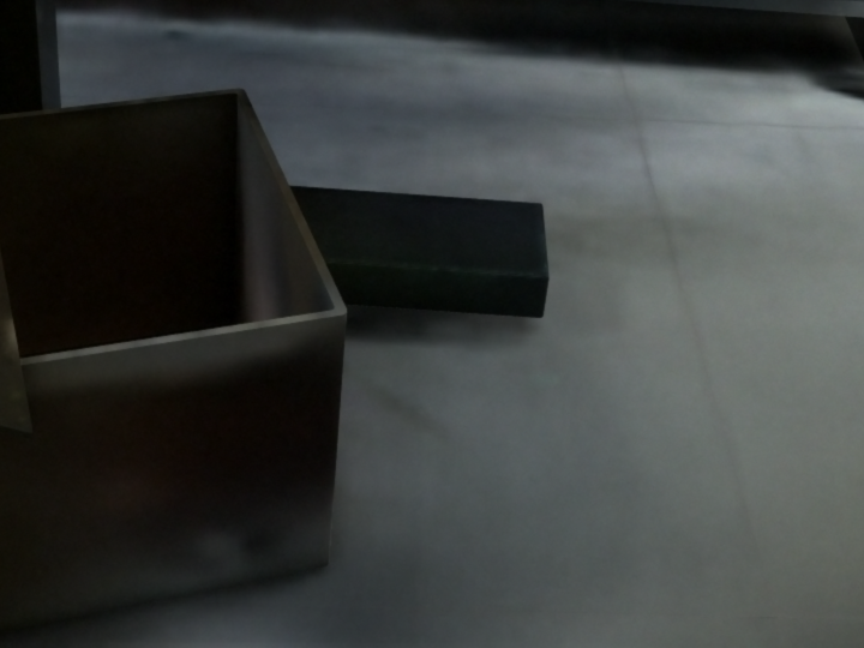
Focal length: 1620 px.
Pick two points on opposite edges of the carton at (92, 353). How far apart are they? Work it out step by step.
Physical size ≈ 22.4 cm
Opposite edges: (68, 107), (118, 608)
Size in pixels = sqrt((118 - 68)^2 + (608 - 107)^2) = 503 px
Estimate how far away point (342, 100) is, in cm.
103.4
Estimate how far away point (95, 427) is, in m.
0.63
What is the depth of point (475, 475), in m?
0.77
